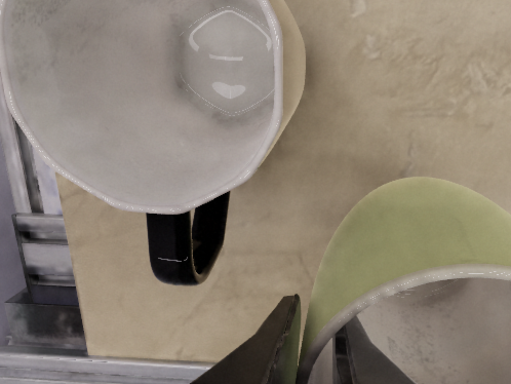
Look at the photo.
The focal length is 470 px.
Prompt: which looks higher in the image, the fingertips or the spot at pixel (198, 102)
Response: The spot at pixel (198, 102)

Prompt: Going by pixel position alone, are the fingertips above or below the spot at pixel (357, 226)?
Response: Below

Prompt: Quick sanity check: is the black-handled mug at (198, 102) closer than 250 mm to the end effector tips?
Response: Yes

